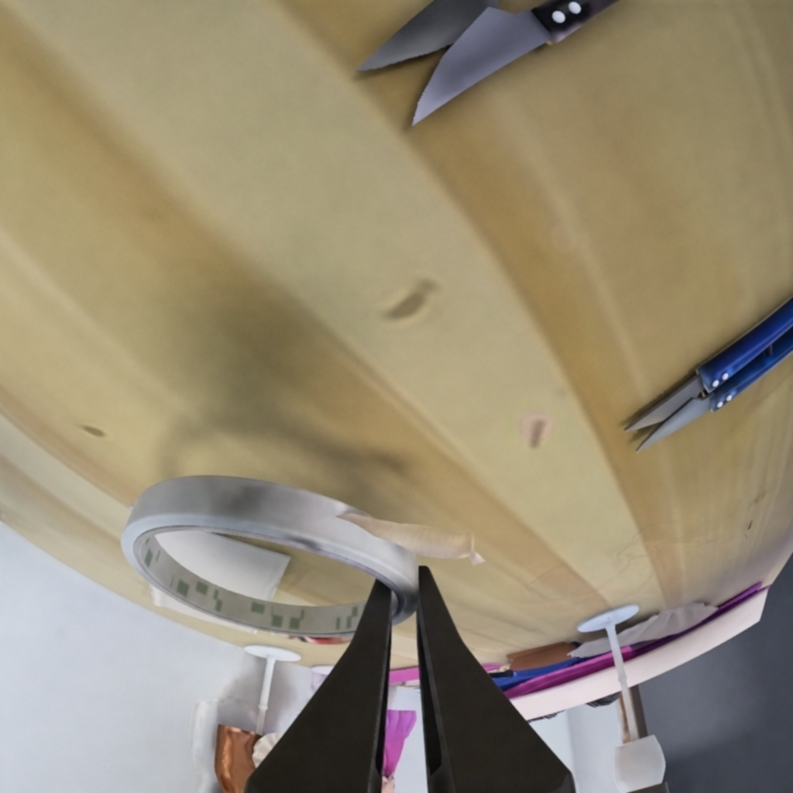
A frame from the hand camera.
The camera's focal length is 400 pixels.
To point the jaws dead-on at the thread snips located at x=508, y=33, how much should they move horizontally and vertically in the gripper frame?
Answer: You'd move 2.0cm right and 13.9cm up.
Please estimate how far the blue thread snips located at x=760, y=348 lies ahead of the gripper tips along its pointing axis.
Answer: 2.3cm in the pointing direction.
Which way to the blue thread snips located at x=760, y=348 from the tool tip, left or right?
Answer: Looks like right.
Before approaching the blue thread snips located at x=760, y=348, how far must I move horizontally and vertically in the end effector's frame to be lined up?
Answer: The gripper should go 12.4cm right and 7.0cm up.
